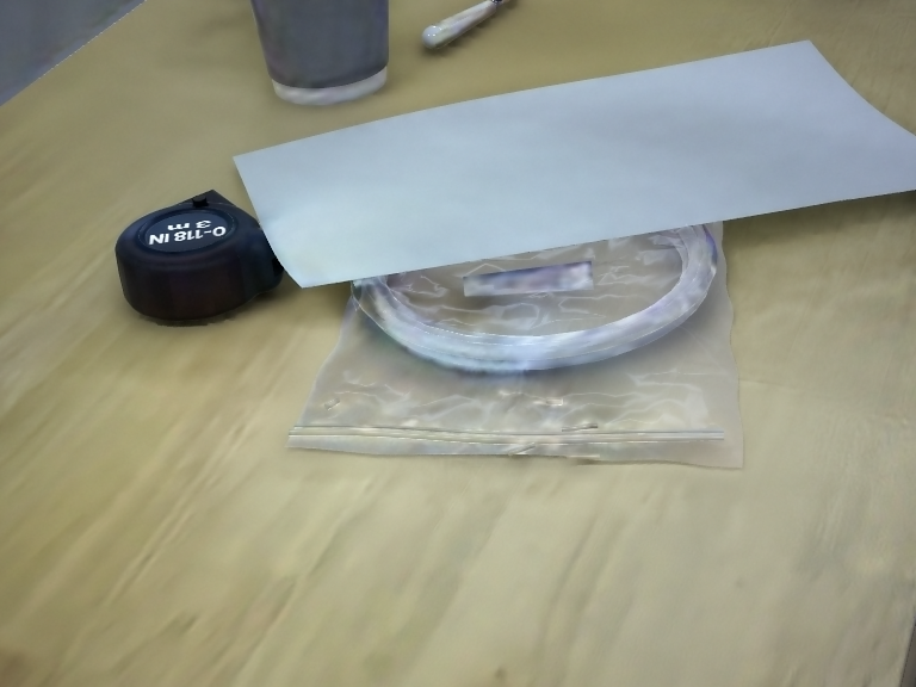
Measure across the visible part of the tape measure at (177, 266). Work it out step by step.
Real span ≈ 6.2 cm
Opposite edges: (121, 288), (264, 233)
Span in the image = sqrt((264 - 121)^2 + (288 - 233)^2) = 153 px
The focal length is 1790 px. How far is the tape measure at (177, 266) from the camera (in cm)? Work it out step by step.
Depth = focal length * real span / span in the image = 1790 * 6.2 / 153 = 72.5 cm
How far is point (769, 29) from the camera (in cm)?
93.9
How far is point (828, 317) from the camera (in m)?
0.683
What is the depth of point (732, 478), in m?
0.599
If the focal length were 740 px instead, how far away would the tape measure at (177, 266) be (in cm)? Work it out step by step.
Depth = focal length * real span / span in the image = 740 * 6.2 / 153 = 30.0 cm
